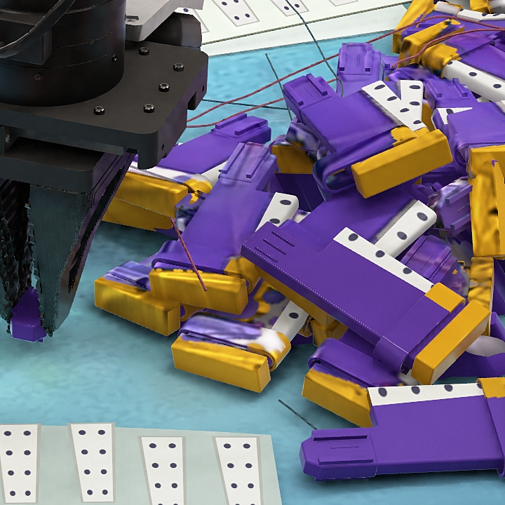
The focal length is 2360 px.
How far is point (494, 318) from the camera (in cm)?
84.3
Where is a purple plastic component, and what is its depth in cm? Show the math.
Pixel: (382, 285)
Opposite edges: (254, 232), (463, 352)
Size in the image = sqrt((463 - 254)^2 + (352 - 232)^2) = 241 px
True size ≈ 8.5 cm
Distance = focal length * true size / size in the image = 2360 * 8.5 / 241 = 83.2 cm
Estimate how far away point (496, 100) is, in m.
0.938
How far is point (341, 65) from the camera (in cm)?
92.6
